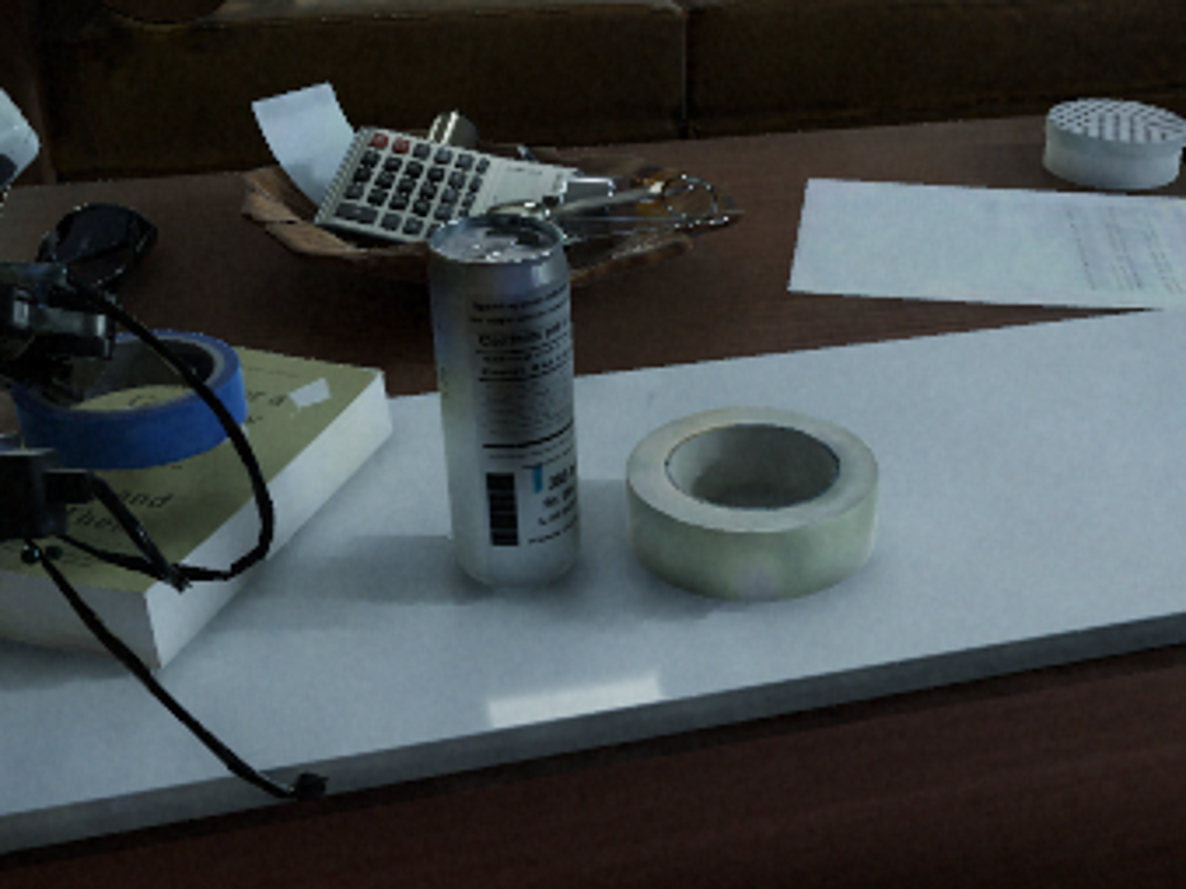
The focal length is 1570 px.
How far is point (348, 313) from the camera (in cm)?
94.9
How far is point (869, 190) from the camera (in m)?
1.16
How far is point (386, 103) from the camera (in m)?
1.62
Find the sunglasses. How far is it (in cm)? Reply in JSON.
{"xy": [82, 239], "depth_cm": 99.9}
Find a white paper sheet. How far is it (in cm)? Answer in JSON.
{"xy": [1012, 225], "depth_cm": 110.3}
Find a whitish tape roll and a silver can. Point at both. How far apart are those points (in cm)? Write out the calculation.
Whitish tape roll: pixel (736, 540), depth ≈ 67.3 cm
Silver can: pixel (526, 372), depth ≈ 64.1 cm
Gap across the image ≈ 11.0 cm
Depth gap = 67.3 - 64.1 = 3.2 cm
Distance = sqrt(gap across the image^2 + depth gap^2) = sqrt(11.0^2 + 3.2^2) = 11.5 cm
